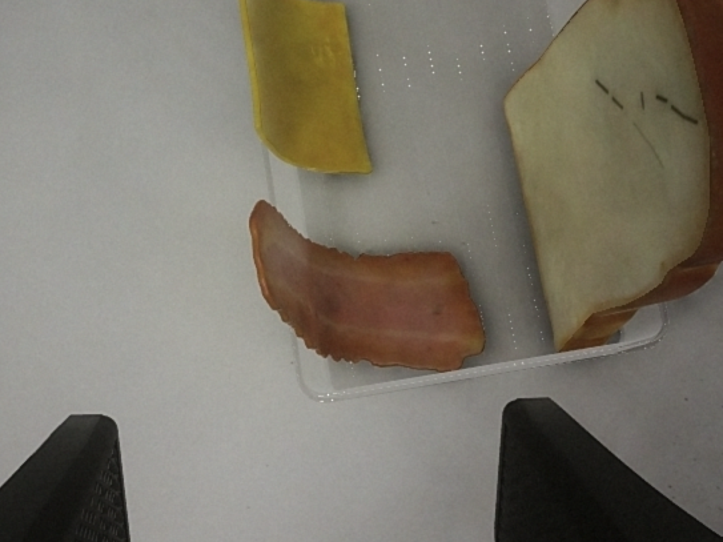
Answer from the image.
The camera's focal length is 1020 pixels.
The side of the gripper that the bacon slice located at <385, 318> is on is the right.
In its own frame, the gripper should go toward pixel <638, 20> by 107mm right and 16mm up.
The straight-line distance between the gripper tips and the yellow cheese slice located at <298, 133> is 301mm.
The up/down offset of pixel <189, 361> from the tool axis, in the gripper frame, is 135mm down.
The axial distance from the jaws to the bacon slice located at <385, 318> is 267mm.
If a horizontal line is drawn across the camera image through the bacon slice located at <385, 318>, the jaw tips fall below it.
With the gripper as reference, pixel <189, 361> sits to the left.
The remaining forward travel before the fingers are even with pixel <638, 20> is 216mm.
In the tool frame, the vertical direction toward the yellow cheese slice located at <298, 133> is down.
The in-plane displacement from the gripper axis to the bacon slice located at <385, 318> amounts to 38mm right and 112mm down.
